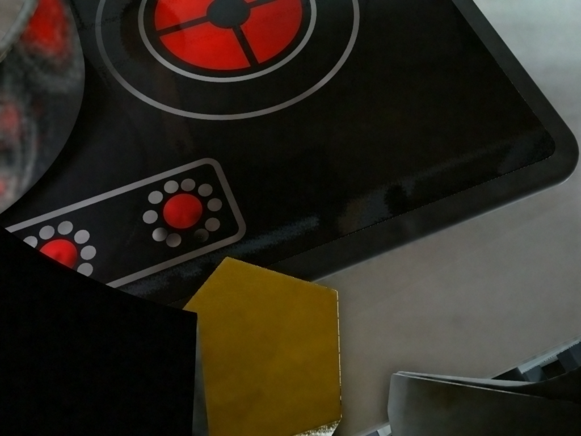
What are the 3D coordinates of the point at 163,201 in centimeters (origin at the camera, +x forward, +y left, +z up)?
(16.6, 3.7, 0.5)

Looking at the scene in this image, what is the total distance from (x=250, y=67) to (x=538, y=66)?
0.096m

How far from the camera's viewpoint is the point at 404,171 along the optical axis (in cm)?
17.0

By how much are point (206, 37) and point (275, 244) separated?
80 mm

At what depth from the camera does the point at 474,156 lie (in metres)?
0.172

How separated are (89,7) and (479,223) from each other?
0.491 ft

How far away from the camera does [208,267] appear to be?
0.514ft

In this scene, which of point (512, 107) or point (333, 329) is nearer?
point (333, 329)

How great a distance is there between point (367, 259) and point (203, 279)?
46 mm

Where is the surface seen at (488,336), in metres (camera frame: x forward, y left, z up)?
(0.152, -0.052, -0.032)

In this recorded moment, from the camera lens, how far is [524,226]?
0.166 metres

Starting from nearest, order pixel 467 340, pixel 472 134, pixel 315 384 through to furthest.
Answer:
pixel 315 384, pixel 467 340, pixel 472 134

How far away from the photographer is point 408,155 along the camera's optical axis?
6.78 inches

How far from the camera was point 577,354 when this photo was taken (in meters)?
0.349

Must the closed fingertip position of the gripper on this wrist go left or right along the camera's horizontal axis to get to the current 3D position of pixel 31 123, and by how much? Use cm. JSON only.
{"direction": "left", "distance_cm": 5.7}

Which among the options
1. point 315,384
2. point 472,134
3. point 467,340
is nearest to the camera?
point 315,384

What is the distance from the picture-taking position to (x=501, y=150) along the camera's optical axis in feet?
0.566

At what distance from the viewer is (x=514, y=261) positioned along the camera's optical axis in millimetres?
161

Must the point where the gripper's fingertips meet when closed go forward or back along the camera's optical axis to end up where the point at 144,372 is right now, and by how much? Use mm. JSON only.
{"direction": "back", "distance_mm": 109}

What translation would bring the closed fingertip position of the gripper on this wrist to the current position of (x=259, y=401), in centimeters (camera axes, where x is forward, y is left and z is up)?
(-2.1, -0.2, 0.4)

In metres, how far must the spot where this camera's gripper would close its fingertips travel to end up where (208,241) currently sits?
0.048

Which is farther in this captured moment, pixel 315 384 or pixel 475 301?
pixel 475 301

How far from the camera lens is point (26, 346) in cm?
1.8

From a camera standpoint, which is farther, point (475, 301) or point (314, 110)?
point (314, 110)

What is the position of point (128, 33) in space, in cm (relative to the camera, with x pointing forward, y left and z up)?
(19.4, 5.5, 6.3)

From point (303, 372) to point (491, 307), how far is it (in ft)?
0.230

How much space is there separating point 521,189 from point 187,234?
0.097 metres
